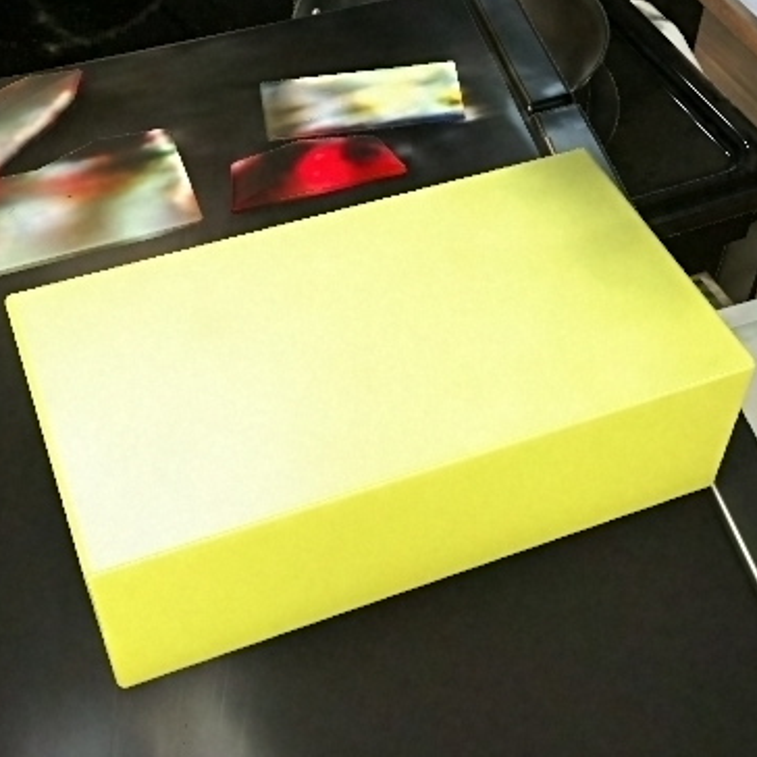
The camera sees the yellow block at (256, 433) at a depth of 30 centimeters.
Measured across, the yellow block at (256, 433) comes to 10 centimeters.
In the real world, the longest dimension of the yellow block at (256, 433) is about 17 centimeters.
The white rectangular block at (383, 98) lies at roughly 47 centimeters from the camera.
